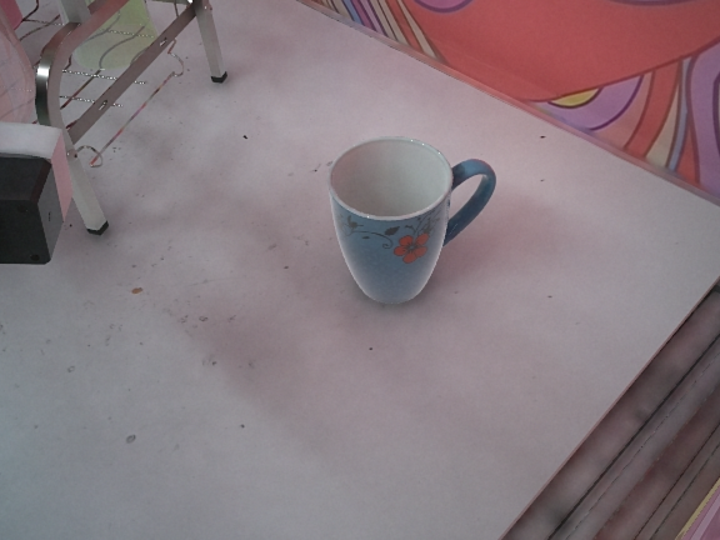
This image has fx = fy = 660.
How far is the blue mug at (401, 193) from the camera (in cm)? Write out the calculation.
Actual span ≈ 9.8 cm
Endpoints: (347, 264), (436, 148)
Span in the image = √((436 − 347)² + (264 − 148)²) = 146 px
Depth = focal length × actual span / span in the image = 660 × 9.8 / 146 = 44.3 cm
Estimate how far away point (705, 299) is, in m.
0.511
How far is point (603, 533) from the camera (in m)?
0.424
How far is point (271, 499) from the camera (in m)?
0.395
